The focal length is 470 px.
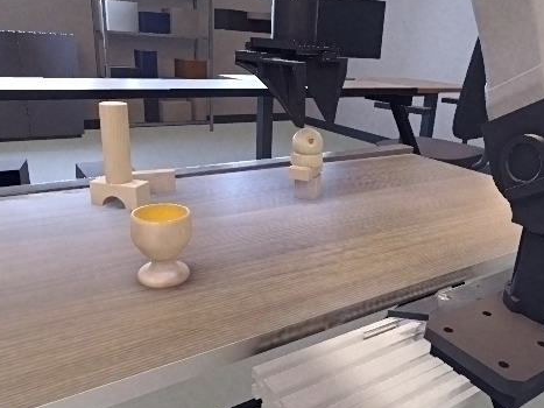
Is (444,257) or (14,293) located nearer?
(14,293)

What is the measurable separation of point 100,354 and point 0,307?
0.106 m

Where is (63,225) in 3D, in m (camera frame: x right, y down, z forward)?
(-0.220, 0.023, 0.518)

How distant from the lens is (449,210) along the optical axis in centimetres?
60.4

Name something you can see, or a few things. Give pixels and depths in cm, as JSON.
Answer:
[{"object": "wooden arch block", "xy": [140, 197], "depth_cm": 56.8}, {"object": "wooden cylinder", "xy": [113, 148], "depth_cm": 55.0}, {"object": "wooden egg cup", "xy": [165, 233], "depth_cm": 37.4}]

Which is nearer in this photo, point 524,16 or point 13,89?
point 524,16

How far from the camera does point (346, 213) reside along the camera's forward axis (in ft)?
1.900

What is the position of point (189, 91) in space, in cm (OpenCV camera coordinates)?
(-11.4, -15.6, 66.5)

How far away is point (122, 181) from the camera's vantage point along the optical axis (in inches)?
22.24

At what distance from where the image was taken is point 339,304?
37.3 cm

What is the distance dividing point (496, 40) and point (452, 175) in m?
0.498

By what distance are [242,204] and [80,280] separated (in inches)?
9.46

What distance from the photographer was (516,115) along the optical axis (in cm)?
29.4

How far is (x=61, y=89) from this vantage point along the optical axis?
584 mm

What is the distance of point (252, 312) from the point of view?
36.0 centimetres

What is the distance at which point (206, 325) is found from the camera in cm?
34.3

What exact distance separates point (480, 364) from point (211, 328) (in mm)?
181

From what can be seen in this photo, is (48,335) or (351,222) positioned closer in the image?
(48,335)
